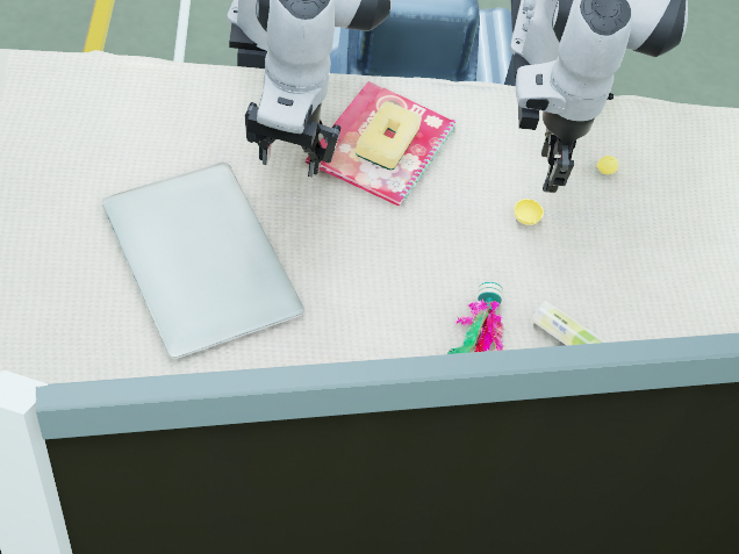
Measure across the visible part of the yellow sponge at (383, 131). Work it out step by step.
Real size ~ 7.3 cm
Edge pixels: (369, 123), (407, 147)
Size in pixels = sqrt((407 - 369)**2 + (147 - 123)**2) = 45 px
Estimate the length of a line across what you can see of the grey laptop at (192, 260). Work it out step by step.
Real size ~ 21.0 cm
Edge pixels: (137, 285), (262, 229)
Size in pixels = sqrt((262 - 137)**2 + (285 - 229)**2) = 137 px
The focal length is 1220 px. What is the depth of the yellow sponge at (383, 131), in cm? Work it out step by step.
Distance = focal length * real size / size in pixels = 1220 * 7.3 / 45 = 197.9 cm
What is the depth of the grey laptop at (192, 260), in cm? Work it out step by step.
Distance = focal length * real size / size in pixels = 1220 * 21.0 / 137 = 187.0 cm
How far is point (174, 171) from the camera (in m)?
1.928
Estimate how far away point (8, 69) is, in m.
2.000
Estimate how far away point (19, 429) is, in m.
0.561
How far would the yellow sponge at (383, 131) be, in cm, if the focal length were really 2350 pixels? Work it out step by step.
Distance = focal length * real size / size in pixels = 2350 * 7.3 / 45 = 381.2 cm
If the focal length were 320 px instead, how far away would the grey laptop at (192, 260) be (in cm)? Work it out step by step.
Distance = focal length * real size / size in pixels = 320 * 21.0 / 137 = 49.1 cm
